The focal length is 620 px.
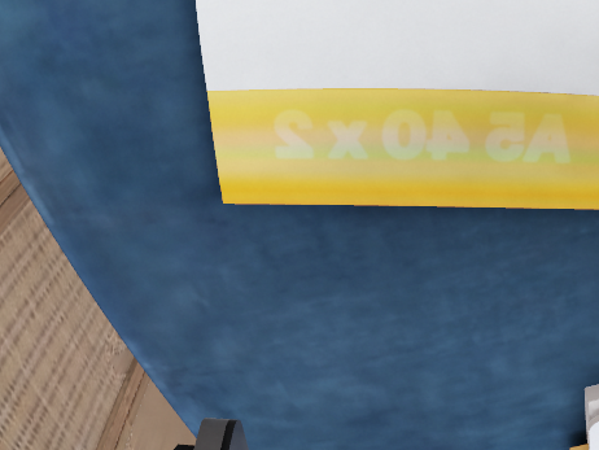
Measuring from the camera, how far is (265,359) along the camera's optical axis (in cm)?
30.3

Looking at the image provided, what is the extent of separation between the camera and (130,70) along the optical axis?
0.747 ft

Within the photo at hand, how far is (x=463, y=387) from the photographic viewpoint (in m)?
0.297

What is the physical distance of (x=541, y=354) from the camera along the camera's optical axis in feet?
0.917

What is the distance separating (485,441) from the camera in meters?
0.320

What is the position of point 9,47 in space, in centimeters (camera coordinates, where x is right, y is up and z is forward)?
(-12.0, 7.1, 22.8)

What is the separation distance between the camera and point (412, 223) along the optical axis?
0.248 m

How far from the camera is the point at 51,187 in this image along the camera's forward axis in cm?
26.3

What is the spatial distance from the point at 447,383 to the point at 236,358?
0.106 metres

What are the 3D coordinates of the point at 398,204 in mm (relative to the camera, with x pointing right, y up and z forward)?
(38, 8, 238)

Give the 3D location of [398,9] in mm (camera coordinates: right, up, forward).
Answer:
(31, 71, 193)

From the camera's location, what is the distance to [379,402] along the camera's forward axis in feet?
1.018

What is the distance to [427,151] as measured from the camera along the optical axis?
8.77 inches
